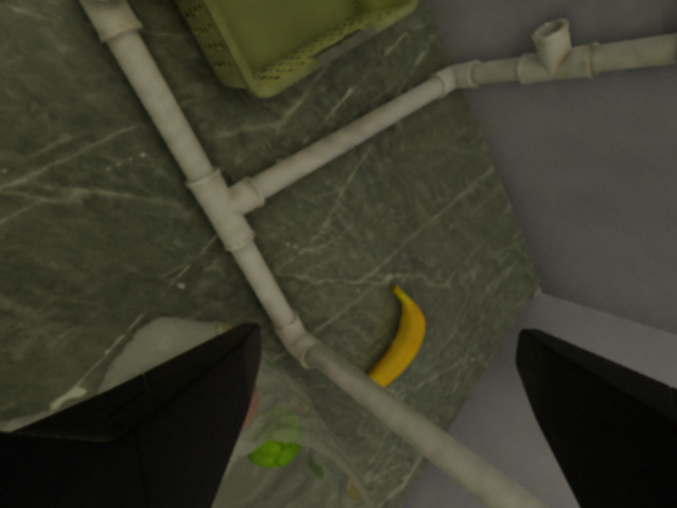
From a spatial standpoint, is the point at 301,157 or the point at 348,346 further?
the point at 348,346

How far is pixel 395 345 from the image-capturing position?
59.9 centimetres

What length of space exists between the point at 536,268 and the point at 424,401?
14.55 inches

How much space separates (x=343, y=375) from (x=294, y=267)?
14.1 cm

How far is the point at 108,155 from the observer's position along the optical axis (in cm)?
34.7

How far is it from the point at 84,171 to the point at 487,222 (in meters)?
0.586

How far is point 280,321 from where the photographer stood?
0.457 meters

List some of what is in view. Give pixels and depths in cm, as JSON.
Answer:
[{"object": "yellow banana", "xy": [413, 328], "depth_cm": 59.0}]

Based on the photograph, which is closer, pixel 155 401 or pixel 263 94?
pixel 155 401

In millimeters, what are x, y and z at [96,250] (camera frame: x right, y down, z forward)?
(-208, -3, 359)

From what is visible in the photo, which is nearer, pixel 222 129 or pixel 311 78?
pixel 222 129

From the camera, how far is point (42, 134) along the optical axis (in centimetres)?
31.8

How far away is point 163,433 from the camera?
6.3 cm

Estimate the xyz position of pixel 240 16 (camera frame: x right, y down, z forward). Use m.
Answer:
(-0.091, -0.221, 0.379)

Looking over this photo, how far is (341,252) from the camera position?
521mm

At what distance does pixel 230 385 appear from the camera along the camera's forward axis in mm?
86

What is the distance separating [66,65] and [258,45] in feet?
0.537

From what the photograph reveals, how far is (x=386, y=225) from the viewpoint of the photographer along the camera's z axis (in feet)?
1.826
